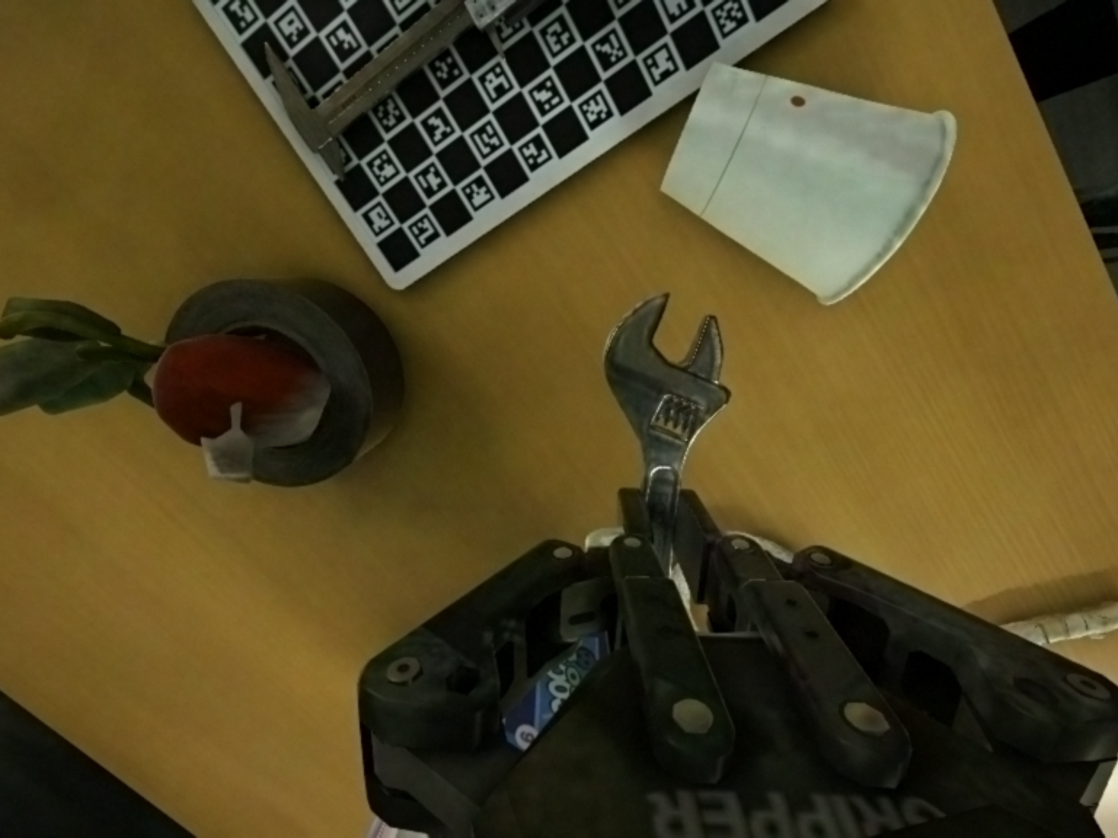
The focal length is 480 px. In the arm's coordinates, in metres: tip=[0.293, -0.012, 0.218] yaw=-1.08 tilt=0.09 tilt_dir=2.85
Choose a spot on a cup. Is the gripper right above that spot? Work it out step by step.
Cup: pixel (759, 176)
Spot straight below the gripper: (633, 394)
Gap right in the image ≈ 0.044 m
Gap up in the image ≈ 0.123 m
Image right, in the arm's axes = (cos(yaw), sin(yaw)) = (cos(-1.08), sin(-1.08)) = (0.471, -0.882)
Image up, in the arm's axes = (-sin(yaw), cos(yaw)) = (0.882, 0.471)
Move = gap right · image right + gap up · image up = 0.044 · (0.471, -0.882) + 0.123 · (0.882, 0.471) = (0.129, 0.019) m
New position = tip + move = (0.293, -0.012) + (0.129, 0.019) = (0.422, 0.007) m
Distance to move = √(0.129² + 0.019²) = 0.130 m
Lined up (within 0.02 m)? 0.130 ≥ 0.02, so no
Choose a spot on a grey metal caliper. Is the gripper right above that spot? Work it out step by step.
Grey metal caliper: pixel (326, 122)
Spot straight below the gripper: (633, 394)
Gap right in the image ≈ -0.184 m
Gap up in the image ≈ 0.150 m
Image right, in the arm's axes = (cos(yaw), sin(yaw)) = (cos(-1.08), sin(-1.08)) = (0.471, -0.882)
Image up, in the arm's axes = (-sin(yaw), cos(yaw)) = (0.882, 0.471)
Move = gap right · image right + gap up · image up = -0.184 · (0.471, -0.882) + 0.150 · (0.882, 0.471) = (0.046, 0.233) m
New position = tip + move = (0.293, -0.012) + (0.046, 0.233) = (0.339, 0.221) m
Distance to move = √(0.046² + 0.233²) = 0.237 m
Lined up (within 0.02 m)? 0.237 ≥ 0.02, so no
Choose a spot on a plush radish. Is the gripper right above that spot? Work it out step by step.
Plush radish: pixel (226, 406)
Spot straight below the gripper: (633, 394)
Gap right in the image ≈ -0.205 m
Gap up in the image ≈ 0.007 m (as if seen from straight overhead; perspective puts the point's pixel below the landing spot)
Image right, in the arm's axes = (cos(yaw), sin(yaw)) = (cos(-1.08), sin(-1.08)) = (0.471, -0.882)
Image up, in the arm's axes = (-sin(yaw), cos(yaw)) = (0.882, 0.471)
Move = gap right · image right + gap up · image up = -0.205 · (0.471, -0.882) + 0.007 · (0.882, 0.471) = (-0.090, 0.184) m
New position = tip + move = (0.293, -0.012) + (-0.090, 0.184) = (0.203, 0.172) m
Distance to move = √((-0.090)² + 0.184²) = 0.205 m
Lined up (within 0.02 m)? 0.205 ≥ 0.02, so no
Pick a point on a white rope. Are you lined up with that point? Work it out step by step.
White rope: pixel (1098, 626)
Spot straight below the gripper: (633, 394)
Gap right in the image ≈ 0.338 m
Gap up in the image ≈ -0.146 m
Image right, in the arm's axes = (cos(yaw), sin(yaw)) = (cos(-1.08), sin(-1.08)) = (0.471, -0.882)
Image up, in the arm's axes = (-sin(yaw), cos(yaw)) = (0.882, 0.471)
Move = gap right · image right + gap up · image up = 0.338 · (0.471, -0.882) + (-0.146) · (0.882, 0.471) = (0.030, -0.367) m
New position = tip + move = (0.293, -0.012) + (0.030, -0.367) = (0.323, -0.379) m
Distance to move = √(0.030² + (-0.367)²) = 0.368 m
Lined up (within 0.02 m)? 0.368 ≥ 0.02, so no
